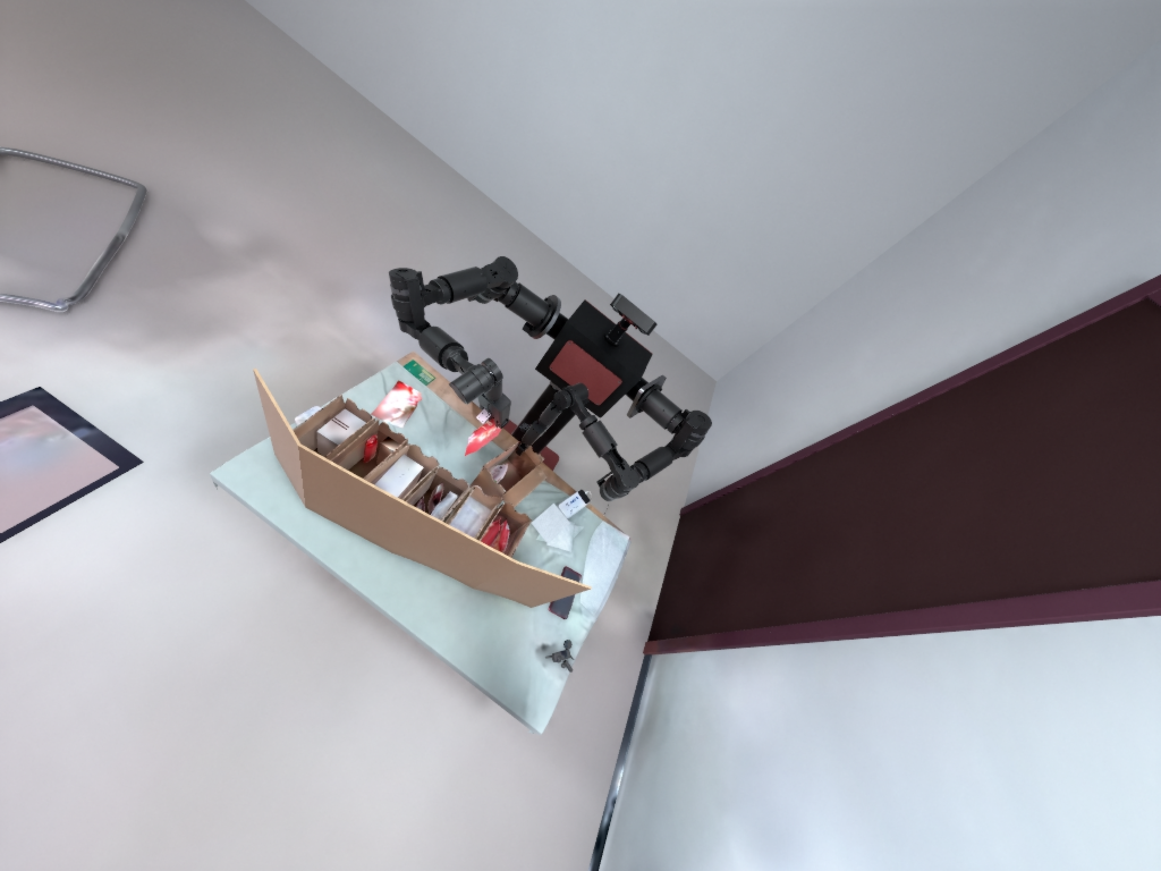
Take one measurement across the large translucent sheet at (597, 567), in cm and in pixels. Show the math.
True size ≈ 34.7 cm
Opposite edges: (582, 604), (615, 527)
Size in the image = sqrt((615 - 582)^2 + (604 - 527)^2) = 84 px
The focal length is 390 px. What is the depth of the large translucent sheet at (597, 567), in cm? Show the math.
Depth = focal length * true size / size in the image = 390 * 34.7 / 84 = 161.1 cm
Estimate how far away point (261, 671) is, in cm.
132.4
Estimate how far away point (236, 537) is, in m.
1.457
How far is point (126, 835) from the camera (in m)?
1.056
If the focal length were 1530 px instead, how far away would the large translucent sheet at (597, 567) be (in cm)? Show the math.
Depth = focal length * true size / size in the image = 1530 * 34.7 / 84 = 632.0 cm
